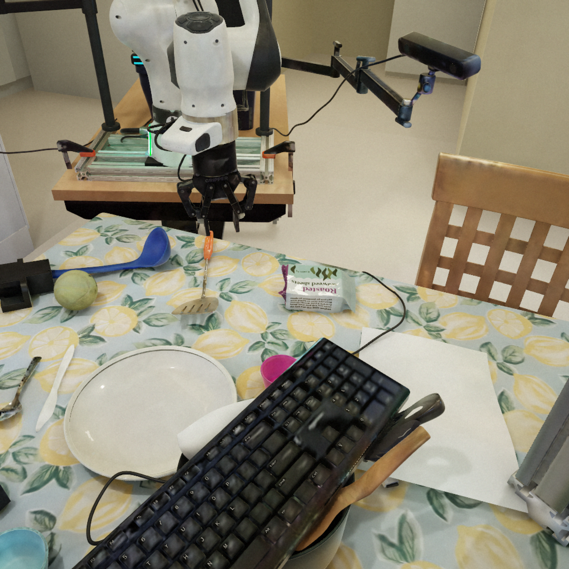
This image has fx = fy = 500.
Tell me how far into the scene the black keyboard seen at 263,488 sits, measured from the camera. Use a full sentence.
The distance between the lens and the black keyboard seen at 263,488 is 47.9 centimetres.

Give me the range from the camera to the thin white utensil seen at 48,405. Use a full sentence.
The thin white utensil seen at 48,405 lies at roughly 67.5 centimetres from the camera.

How far is the thin white utensil seen at 48,405 to the chair seen at 515,186? Use a full sentence.
The estimated distance from the chair seen at 515,186 to the thin white utensil seen at 48,405 is 85.0 centimetres.

Quick one: depth of the green ball seen at 75,284? Use a full sentence.
The scene depth at the green ball seen at 75,284 is 79.9 centimetres.

Let me know the depth of the seaweed snack pack seen at 329,295. Use a full sentence.
The range from the camera to the seaweed snack pack seen at 329,295 is 83.1 centimetres.

Tell me the distance from the viewpoint to the chair seen at 515,186. Use a full sentence.
The chair seen at 515,186 appears at a camera distance of 90.8 centimetres.

How far is the point at 545,280 from where the picture was taken? Use a full sentence.
The scene depth at the point at 545,280 is 227.5 centimetres.

Seen from the camera, which is farther off, the point at 397,470 or the point at 158,58? Use a full sentence.
Of the two, the point at 397,470 and the point at 158,58, the farther is the point at 158,58.

